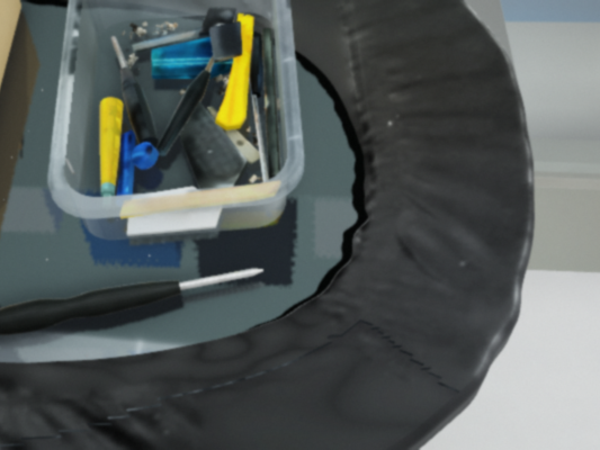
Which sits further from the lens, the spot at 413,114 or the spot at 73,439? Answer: the spot at 413,114
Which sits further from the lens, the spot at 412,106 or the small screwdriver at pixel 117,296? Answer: the spot at 412,106
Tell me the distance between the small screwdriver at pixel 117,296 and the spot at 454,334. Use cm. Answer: approx. 15.6 centimeters
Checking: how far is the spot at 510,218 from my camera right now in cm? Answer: approx. 47.0 centimeters
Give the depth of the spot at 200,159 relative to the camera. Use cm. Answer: approx. 48.9 centimeters
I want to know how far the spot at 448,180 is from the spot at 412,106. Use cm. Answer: approx. 5.3 centimeters
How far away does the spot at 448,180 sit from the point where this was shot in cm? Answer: approx. 48.4 centimeters
